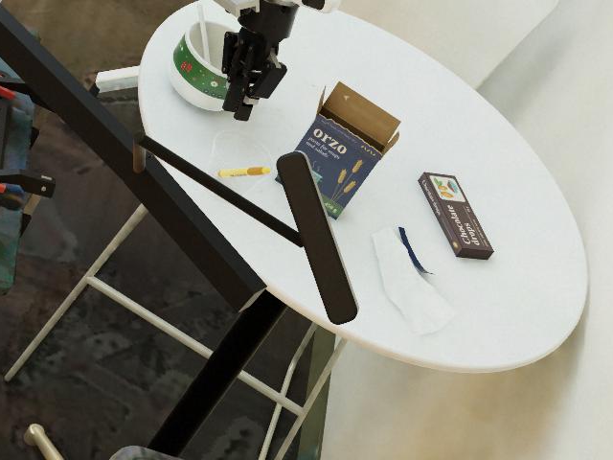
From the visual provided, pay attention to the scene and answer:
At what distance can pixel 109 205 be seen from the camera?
4.369 meters

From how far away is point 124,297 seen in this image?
370.7 cm

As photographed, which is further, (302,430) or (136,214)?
(302,430)

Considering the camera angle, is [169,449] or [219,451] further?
[219,451]

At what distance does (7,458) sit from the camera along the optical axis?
3717mm

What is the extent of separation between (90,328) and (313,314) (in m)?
1.430

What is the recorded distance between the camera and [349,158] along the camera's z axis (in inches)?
111.18

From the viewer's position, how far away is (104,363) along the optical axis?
402.0 centimetres

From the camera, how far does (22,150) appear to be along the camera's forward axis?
2.926 m

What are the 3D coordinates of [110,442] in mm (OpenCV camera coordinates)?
(-376, 408, 3877)

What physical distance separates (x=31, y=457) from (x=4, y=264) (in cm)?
108.2

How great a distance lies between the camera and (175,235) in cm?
205.4

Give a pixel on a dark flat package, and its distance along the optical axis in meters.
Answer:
(463, 244), 2.964 meters

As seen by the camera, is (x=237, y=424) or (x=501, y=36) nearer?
(x=501, y=36)

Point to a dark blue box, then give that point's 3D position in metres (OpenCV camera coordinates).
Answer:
[355,122], at (0.069, -0.151, 2.840)

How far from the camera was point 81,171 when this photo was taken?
440.4 centimetres

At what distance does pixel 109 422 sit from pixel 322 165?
1.236m

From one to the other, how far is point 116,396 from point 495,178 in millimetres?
1121

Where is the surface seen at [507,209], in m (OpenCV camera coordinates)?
(0.310, -0.032, 3.127)
